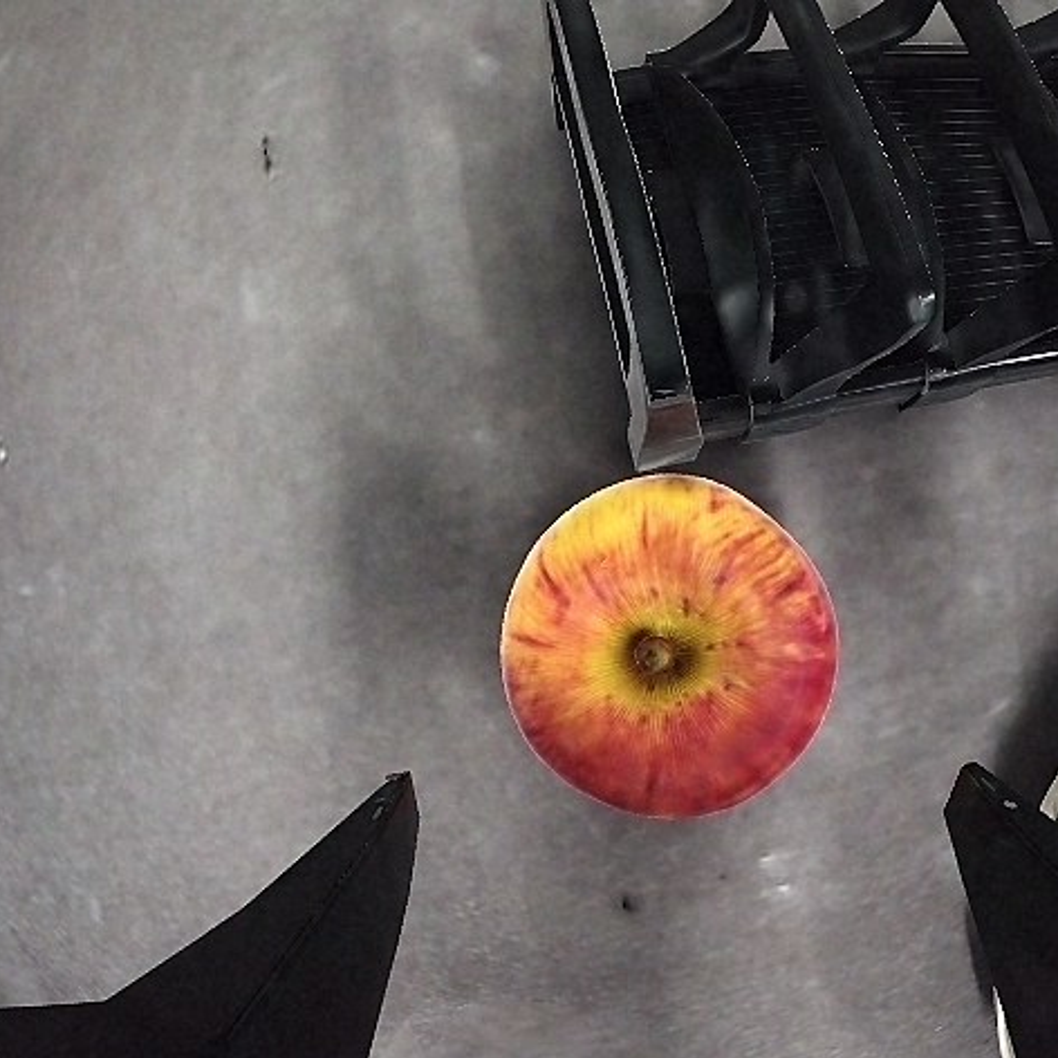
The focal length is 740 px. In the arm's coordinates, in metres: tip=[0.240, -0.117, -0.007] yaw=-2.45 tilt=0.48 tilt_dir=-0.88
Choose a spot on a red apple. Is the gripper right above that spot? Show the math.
Red apple: at (644, 653)
Where the gripper would land: (682, 779)
Offset right in the picture ≈ -0.006 m
Offset up in the picture ≈ 0.022 m
Picture right, in the arm's axes = (cos(yaw), sin(yaw)) = (cos(-2.45), sin(-2.45)) = (-0.770, -0.638)
Picture up, in the arm's axes = (-sin(yaw), cos(yaw)) = (0.638, -0.770)
Move = offset right × picture right + offset up × picture up = -0.006 × (-0.770, -0.638) + 0.022 × (0.638, -0.770) = (0.019, -0.013) m
Target = tip + move = (0.240, -0.117) + (0.019, -0.013) = (0.259, -0.130) m
Length of the move = √(0.019² + (-0.013)²) = 0.023 m
Lined up (within 0.02 m)? 0.023 ≥ 0.02, so no
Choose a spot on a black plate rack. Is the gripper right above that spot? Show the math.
Black plate rack: at (873, 223)
Where the gripper would land: (682, 779)
Offset right in the picture ≈ 0.037 m
Offset up in the picture ≈ 0.103 m
Picture right, in the arm's axes = (cos(yaw), sin(yaw)) = (cos(-2.45), sin(-2.45)) = (-0.770, -0.638)
Picture up, in the arm's axes = (-sin(yaw), cos(yaw)) = (0.638, -0.770)
Move = offset right × picture right + offset up × picture up = 0.037 × (-0.770, -0.638) + 0.103 × (0.638, -0.770) = (0.037, -0.103) m
Target = tip + move = (0.240, -0.117) + (0.037, -0.103) = (0.277, -0.220) m
Length of the move = √(0.037² + (-0.103)²) = 0.109 m
Lined up (within 0.02 m)? 0.109 ≥ 0.02, so no
